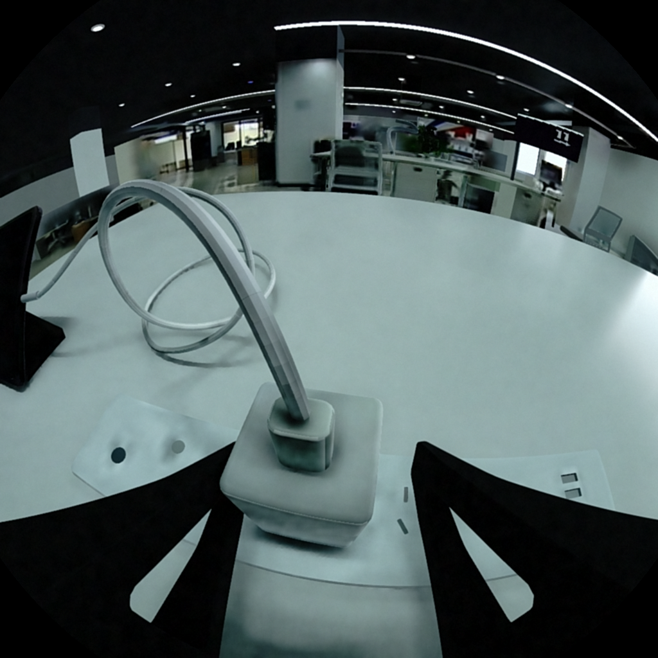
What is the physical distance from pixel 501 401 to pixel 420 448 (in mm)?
98

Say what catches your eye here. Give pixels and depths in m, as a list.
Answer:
- white charger plug [293,487]: 0.052 m
- white charging cable [170,195]: 0.040 m

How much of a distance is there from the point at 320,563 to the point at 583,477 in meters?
0.138

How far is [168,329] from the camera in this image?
183mm

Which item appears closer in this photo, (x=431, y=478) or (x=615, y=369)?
(x=431, y=478)

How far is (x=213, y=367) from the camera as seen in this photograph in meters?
0.157

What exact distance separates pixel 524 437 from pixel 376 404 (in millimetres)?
111

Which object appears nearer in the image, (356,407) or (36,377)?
(356,407)

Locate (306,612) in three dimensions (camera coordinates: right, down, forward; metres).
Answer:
(-0.008, 0.101, 0.061)

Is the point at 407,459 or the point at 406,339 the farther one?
the point at 406,339

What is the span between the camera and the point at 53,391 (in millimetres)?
126

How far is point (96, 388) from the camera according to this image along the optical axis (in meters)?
0.134

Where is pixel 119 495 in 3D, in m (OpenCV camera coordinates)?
(-0.037, 0.029, 0.032)

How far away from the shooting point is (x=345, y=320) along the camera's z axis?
19.5 cm

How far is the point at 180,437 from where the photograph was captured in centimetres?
11.3

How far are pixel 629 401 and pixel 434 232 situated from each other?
330mm

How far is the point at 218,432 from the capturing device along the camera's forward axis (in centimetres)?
11.8

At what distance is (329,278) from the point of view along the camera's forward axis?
24.3cm
